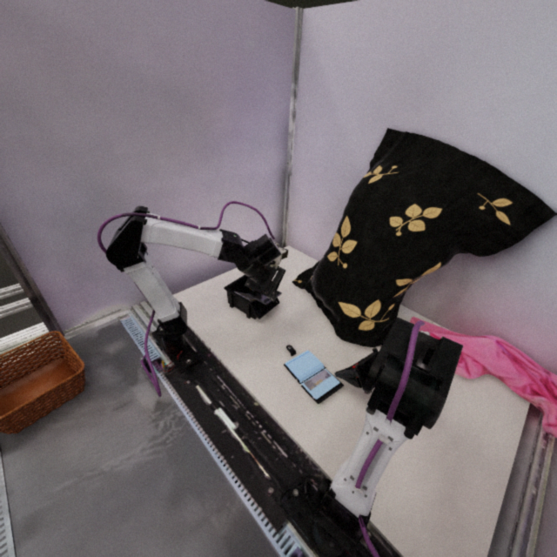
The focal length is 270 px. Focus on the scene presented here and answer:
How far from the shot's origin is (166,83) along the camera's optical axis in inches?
31.51

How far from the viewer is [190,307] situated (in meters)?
1.049

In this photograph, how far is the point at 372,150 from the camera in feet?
3.205

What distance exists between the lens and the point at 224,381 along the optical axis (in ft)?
2.661

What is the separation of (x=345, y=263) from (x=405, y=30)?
0.688 meters

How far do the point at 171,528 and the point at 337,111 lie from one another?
4.203 feet

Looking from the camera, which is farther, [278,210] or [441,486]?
[278,210]

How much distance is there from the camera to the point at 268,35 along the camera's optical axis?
0.936 metres

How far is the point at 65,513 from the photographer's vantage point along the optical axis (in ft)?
1.774

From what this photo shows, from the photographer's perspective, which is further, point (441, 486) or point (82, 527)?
point (441, 486)

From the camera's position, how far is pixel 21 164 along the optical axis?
672 mm

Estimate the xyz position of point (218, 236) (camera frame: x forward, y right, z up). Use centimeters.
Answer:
(68.0, -14.8, 10.5)

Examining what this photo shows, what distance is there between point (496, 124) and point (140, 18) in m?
0.962

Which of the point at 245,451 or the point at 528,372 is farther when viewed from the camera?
the point at 528,372

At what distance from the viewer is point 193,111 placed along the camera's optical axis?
0.885m

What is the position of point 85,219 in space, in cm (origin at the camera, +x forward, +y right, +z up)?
(81.7, -57.6, 17.6)

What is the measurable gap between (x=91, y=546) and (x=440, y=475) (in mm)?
728
